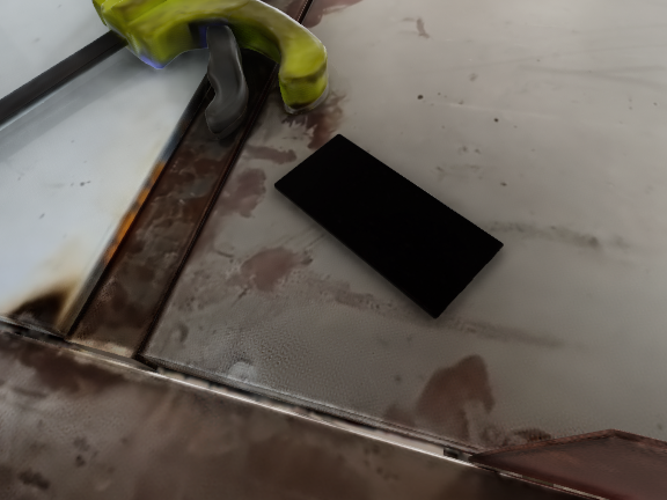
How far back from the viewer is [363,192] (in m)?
0.214

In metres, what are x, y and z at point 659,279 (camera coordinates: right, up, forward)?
(0.147, -0.013, 0.187)

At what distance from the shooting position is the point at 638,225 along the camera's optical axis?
20.2 centimetres

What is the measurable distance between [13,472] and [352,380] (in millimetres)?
141

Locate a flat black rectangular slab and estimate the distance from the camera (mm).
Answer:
(427, 240), 198 mm

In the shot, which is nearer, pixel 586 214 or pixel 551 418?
pixel 551 418

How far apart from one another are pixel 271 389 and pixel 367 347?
45 mm

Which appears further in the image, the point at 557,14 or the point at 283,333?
the point at 557,14

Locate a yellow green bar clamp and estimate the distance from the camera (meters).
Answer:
(145, 27), 0.252 meters

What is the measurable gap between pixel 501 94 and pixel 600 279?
128 mm

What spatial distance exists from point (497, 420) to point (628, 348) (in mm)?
65

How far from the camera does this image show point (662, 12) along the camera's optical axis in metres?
0.288

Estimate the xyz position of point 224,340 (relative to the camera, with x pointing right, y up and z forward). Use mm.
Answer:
(-50, -41, 180)

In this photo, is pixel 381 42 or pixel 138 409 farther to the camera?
pixel 381 42

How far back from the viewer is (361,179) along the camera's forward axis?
218mm

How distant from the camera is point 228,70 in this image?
0.796ft

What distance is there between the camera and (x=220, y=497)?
0.493 ft

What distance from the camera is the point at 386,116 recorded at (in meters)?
0.247

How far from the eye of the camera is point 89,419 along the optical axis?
16.5 centimetres
